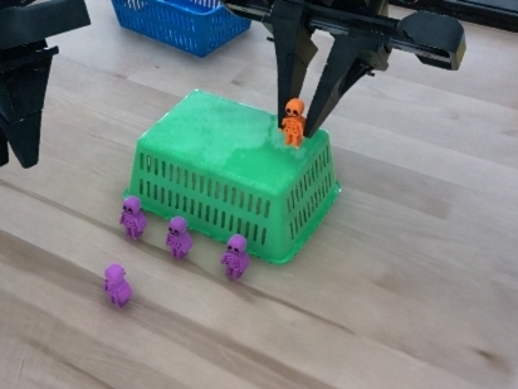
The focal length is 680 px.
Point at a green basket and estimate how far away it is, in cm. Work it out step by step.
Location: (230, 134)
Endpoints: (146, 132), (329, 210)
Apparent size = √((329 - 146)² + (210 - 132)²) = 199 px
True size ≈ 16.0 cm
Depth = focal length · true size / apparent size = 680 · 16.0 / 199 = 54.7 cm
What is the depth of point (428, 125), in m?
0.64
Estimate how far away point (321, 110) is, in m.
0.47
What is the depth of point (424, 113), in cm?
65.6
